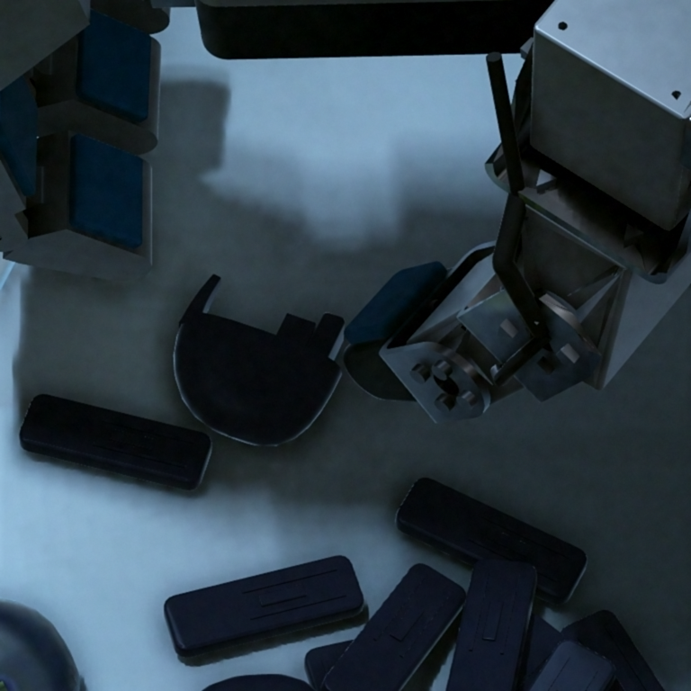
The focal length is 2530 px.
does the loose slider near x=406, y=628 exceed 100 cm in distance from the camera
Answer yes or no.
No.
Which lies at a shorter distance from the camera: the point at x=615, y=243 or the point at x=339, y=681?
point at x=615, y=243
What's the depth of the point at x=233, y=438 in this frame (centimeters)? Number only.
55.9
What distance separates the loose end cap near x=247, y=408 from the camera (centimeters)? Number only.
55.4
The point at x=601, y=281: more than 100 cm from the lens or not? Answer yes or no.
No.
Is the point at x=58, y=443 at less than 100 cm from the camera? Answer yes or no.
Yes.
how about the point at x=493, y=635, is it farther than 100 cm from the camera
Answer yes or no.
No.
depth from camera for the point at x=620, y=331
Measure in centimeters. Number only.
45.7
